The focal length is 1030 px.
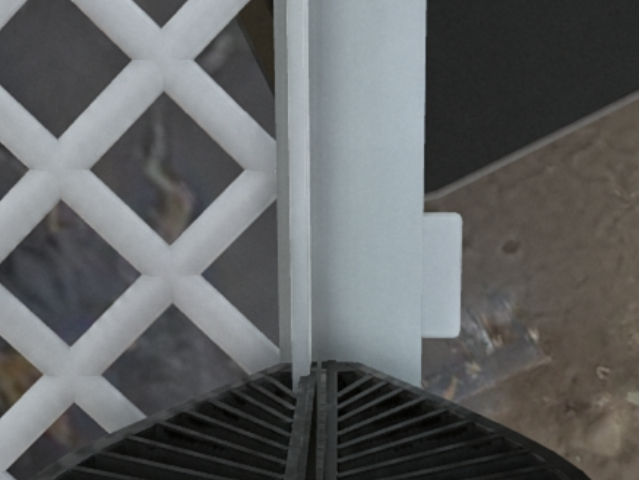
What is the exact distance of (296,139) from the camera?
11.2cm

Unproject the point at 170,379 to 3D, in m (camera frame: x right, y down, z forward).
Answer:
(-0.029, 0.028, 0.204)

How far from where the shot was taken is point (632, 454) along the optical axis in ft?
3.260

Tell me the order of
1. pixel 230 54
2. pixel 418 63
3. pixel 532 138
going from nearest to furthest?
pixel 418 63
pixel 230 54
pixel 532 138

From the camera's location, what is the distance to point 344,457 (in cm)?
9.5

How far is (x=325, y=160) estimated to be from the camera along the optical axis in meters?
0.120

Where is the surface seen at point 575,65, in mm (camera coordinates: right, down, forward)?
(163, -111, 656)

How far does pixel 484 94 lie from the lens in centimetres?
66.2

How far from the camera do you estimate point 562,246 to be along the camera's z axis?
0.953m

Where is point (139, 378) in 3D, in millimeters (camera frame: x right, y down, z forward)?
(-35, 27, 204)

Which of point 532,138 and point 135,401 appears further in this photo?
point 532,138

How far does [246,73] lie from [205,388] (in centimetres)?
6.2

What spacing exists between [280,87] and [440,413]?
41 millimetres

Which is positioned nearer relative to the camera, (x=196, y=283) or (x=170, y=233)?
(x=196, y=283)

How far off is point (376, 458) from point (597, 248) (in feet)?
2.925

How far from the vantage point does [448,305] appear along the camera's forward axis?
4.82 inches

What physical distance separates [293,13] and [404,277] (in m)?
0.033

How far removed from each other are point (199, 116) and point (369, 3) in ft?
0.076

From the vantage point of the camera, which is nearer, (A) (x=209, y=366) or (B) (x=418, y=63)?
(B) (x=418, y=63)

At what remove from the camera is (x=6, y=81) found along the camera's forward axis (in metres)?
0.193

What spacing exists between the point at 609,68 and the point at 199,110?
1.904 feet

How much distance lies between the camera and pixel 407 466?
0.094 meters

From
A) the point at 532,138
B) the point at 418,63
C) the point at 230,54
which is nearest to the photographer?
the point at 418,63
